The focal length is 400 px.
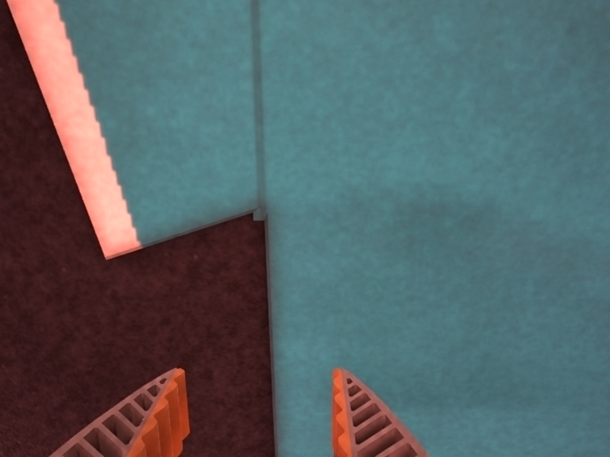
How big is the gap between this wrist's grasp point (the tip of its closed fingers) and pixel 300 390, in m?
0.05

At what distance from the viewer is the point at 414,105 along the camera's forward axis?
0.11 meters

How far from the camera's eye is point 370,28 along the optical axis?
10.4 centimetres

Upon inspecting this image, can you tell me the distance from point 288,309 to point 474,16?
97mm

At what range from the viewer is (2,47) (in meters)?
0.11

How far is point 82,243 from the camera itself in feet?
0.41

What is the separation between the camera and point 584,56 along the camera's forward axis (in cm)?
10.4

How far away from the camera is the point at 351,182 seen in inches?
4.50

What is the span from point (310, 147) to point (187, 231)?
0.04m

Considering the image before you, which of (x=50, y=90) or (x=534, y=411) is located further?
(x=534, y=411)

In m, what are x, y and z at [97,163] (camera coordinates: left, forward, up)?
(0.060, 0.114, 0.019)

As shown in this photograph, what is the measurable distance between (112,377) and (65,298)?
32 mm

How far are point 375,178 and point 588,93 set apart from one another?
0.06 m

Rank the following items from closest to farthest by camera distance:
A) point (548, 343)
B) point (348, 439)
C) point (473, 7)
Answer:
point (348, 439) → point (473, 7) → point (548, 343)

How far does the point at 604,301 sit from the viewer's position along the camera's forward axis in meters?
0.12

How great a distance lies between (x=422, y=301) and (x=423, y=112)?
0.187 feet

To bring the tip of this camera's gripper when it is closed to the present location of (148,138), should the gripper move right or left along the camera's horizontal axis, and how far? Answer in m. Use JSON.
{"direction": "left", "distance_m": 0.034}

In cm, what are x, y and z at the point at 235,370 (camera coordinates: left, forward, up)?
(2.4, 13.6, -4.9)

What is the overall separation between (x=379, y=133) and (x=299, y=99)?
0.079 ft

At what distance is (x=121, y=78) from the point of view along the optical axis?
10.8cm

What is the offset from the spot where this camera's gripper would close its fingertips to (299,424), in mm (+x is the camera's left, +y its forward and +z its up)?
(-8, 53, -28)

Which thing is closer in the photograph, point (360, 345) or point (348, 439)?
point (348, 439)

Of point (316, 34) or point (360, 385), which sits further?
point (316, 34)

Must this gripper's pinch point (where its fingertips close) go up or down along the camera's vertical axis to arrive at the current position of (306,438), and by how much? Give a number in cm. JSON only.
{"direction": "down", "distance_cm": 3.3}

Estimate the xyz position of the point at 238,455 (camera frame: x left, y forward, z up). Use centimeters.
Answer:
(2.4, 14.5, -8.4)

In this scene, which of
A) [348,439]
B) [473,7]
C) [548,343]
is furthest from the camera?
[548,343]

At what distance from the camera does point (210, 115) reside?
0.11m
